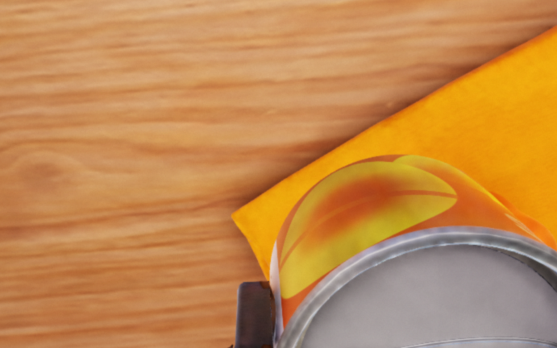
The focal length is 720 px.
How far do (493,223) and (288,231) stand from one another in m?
0.054

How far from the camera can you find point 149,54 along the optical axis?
28.2 cm

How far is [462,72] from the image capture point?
0.943 ft

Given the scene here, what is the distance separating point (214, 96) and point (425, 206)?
0.536 ft

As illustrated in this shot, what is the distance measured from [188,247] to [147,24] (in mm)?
93

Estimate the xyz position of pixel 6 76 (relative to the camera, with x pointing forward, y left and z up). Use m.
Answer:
(0.282, 0.107, 0.039)

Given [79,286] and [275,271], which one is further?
[79,286]

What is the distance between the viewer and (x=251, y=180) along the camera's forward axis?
0.972 ft

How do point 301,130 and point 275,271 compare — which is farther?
point 301,130

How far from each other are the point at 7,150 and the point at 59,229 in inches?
1.53

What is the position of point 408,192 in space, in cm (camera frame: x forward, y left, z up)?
(14.6, -2.6, -0.4)

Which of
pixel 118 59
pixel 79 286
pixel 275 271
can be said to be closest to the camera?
pixel 275 271

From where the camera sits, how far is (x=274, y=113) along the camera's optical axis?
11.39 inches

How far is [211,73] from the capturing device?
284 millimetres

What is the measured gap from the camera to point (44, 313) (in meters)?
0.309

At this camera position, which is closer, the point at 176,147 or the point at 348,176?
the point at 348,176

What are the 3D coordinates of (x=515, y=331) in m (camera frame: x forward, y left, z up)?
(0.136, -0.045, -0.030)

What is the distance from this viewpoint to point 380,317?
0.135m

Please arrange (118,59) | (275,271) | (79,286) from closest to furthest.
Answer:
(275,271) → (118,59) → (79,286)

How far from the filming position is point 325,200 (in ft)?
0.533

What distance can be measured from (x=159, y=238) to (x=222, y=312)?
4.3cm

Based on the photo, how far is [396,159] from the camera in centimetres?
17.2

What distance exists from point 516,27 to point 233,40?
111mm
